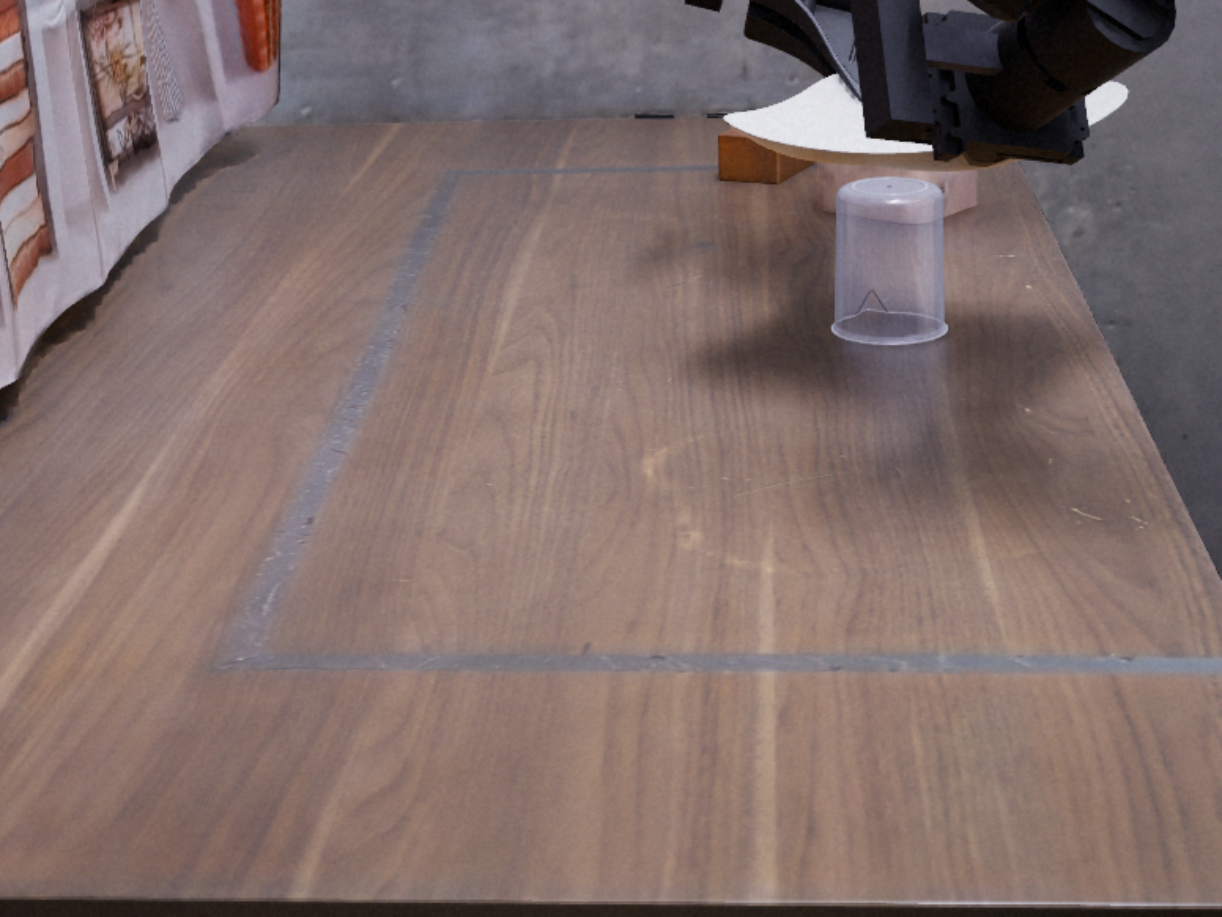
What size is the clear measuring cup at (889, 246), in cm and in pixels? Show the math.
Physical size ~ 11.2 cm
Endpoints: (889, 176), (889, 345)
Size in the image = 345 - 176 = 169 px
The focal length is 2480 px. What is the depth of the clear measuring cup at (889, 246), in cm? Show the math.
Depth = focal length * physical size / size in the image = 2480 * 11.2 / 169 = 164.4 cm
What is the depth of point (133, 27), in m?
1.873
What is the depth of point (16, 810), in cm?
100.2
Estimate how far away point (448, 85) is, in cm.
234.7
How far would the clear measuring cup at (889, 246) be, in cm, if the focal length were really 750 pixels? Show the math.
Depth = focal length * physical size / size in the image = 750 * 11.2 / 169 = 49.7 cm
